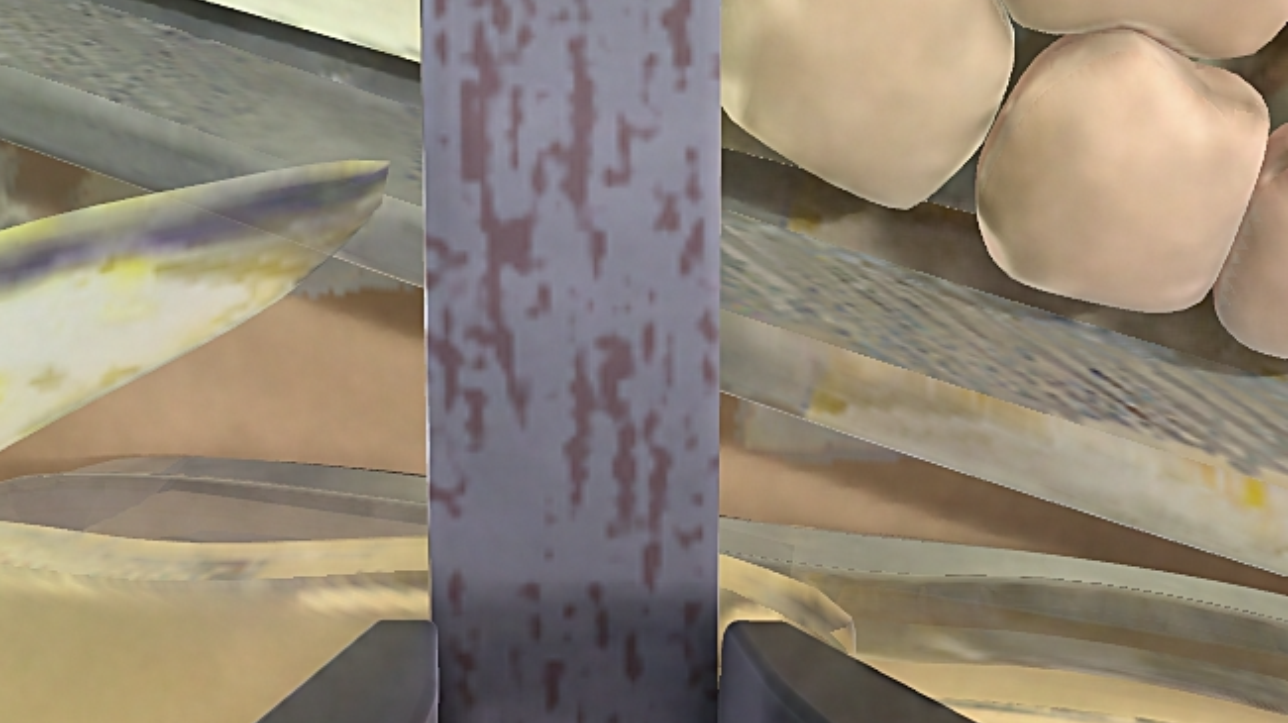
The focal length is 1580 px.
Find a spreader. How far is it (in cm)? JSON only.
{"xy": [607, 153], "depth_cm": 10.5}
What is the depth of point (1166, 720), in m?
0.169
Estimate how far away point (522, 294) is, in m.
0.105
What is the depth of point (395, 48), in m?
0.205
